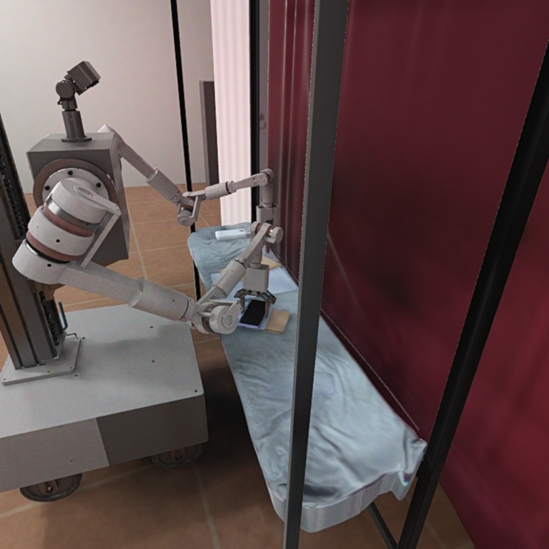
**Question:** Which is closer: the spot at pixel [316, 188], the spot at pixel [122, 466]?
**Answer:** spot at pixel [316, 188]

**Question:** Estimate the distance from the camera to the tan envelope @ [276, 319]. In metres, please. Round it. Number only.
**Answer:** 1.3

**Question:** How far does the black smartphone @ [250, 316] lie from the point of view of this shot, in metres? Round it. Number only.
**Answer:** 1.3

